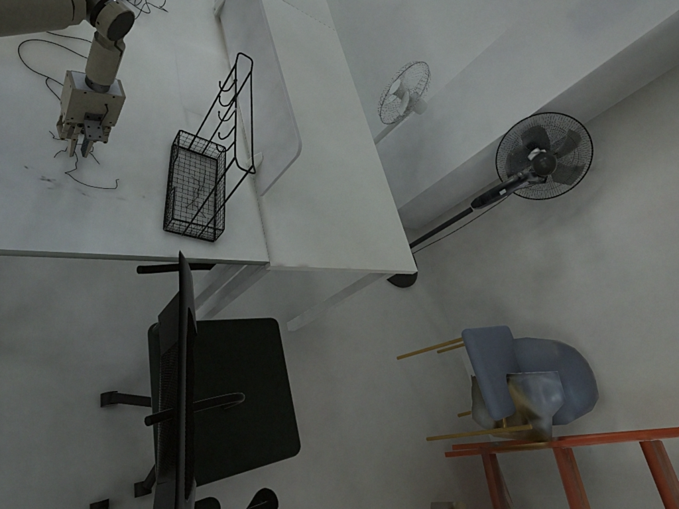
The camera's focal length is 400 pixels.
Operator: distance between the black wire rack at pixel (x=214, y=236) and the standing fan at pixel (x=533, y=156), in feet?
Robot: The 3D distance between the black wire rack at pixel (x=214, y=236) and the standing fan at pixel (x=533, y=156) comes to 5.3 feet.
Operator: Quick one: depth of the spot at (x=37, y=357), in feet?
Robot: The z-distance from the camera to the spot at (x=37, y=357) is 4.1 feet.
Operator: Roughly how far is the mesh office chair at pixel (x=225, y=359) from the spot at (x=390, y=282) in the actual scene, in feet?
Robot: The 3D distance between the mesh office chair at pixel (x=225, y=359) and the spot at (x=390, y=282) comes to 4.7 feet.
Operator: Say the depth of the standing fan at pixel (x=533, y=156). Measure in feet.
Robot: The z-distance from the camera to the standing fan at pixel (x=533, y=156) is 6.2 feet.
Operator: I want to know how far the spot at (x=341, y=258) is from the spot at (x=44, y=506). Measure in feet.
Robot: In the real scene, the spot at (x=341, y=258) and the spot at (x=44, y=506) are separated by 3.5 feet, point to point.
Operator: How far is the spot at (x=162, y=102) to the spot at (x=388, y=344), in feet?
Robot: distance from the spot at (x=162, y=102) to the spot at (x=388, y=344) is roughly 5.5 feet
Operator: So how far away from us is the mesh office chair at pixel (x=225, y=359) in this picture, in feet?
Robot: Looking through the camera, the mesh office chair at pixel (x=225, y=359) is about 3.9 feet away.
Operator: From where this photo was taken, how far away is the black wire rack at pixel (x=214, y=236), in feet?
Robot: From the look of it, the black wire rack at pixel (x=214, y=236) is 3.0 feet from the camera.
